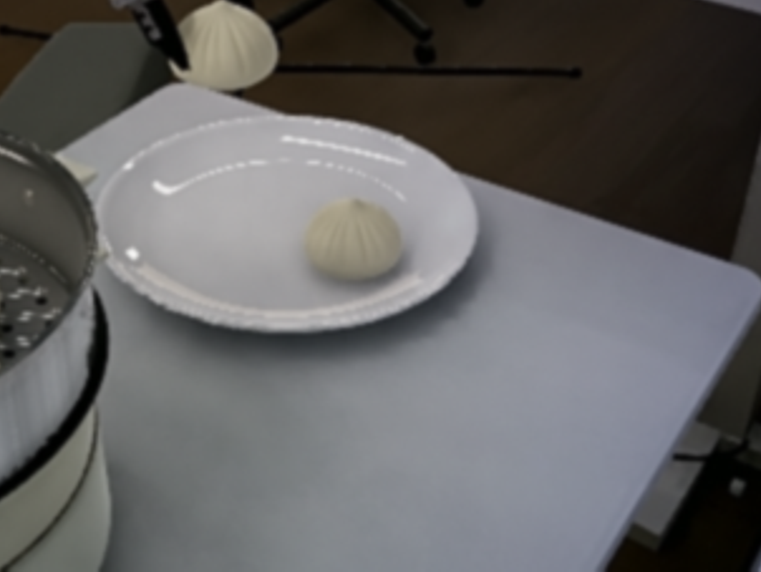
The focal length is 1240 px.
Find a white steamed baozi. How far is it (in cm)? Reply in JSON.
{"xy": [240, 61], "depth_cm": 86.0}
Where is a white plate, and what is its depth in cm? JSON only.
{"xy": [220, 190], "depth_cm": 108.0}
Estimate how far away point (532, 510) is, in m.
0.778
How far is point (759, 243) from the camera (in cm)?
168.7
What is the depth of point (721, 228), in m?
2.366
